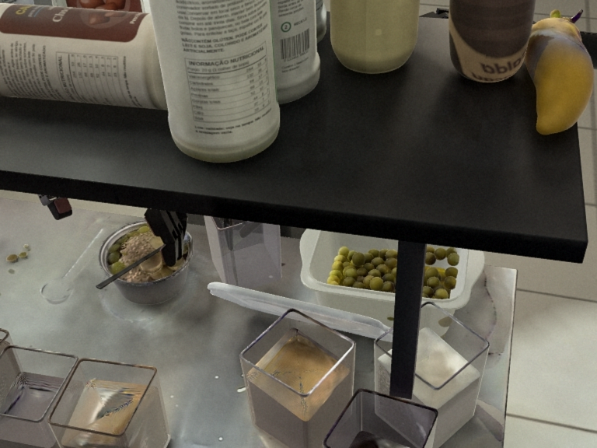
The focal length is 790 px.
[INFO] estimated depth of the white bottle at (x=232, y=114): 21.0in.
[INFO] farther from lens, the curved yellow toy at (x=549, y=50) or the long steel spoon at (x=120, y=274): The long steel spoon.
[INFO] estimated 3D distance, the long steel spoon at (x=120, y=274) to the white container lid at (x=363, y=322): 14.2in.
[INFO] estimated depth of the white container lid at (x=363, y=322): 35.6in.
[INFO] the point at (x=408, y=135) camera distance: 22.9in.
